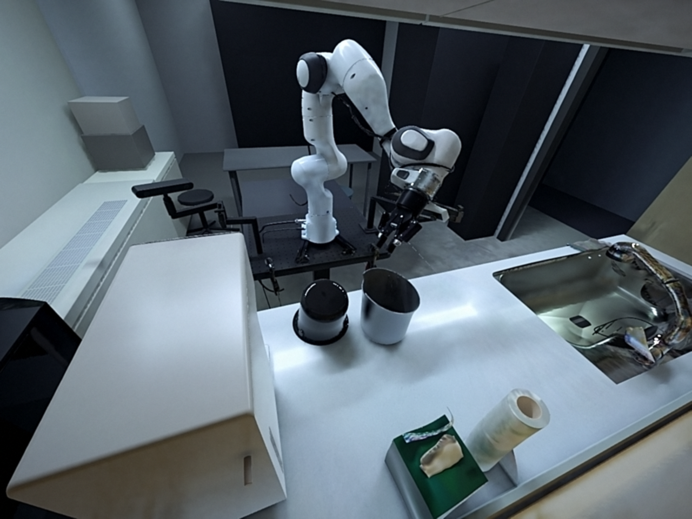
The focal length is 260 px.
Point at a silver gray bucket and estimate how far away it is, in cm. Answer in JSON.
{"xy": [388, 302], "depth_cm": 83.3}
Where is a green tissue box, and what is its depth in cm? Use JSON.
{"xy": [399, 463], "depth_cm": 44.9}
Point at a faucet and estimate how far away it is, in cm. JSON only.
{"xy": [683, 308], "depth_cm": 67.0}
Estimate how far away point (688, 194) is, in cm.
111.0
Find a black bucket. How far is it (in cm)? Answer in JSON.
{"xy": [316, 324], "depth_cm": 66.3}
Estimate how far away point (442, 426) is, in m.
0.474
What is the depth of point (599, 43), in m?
0.308
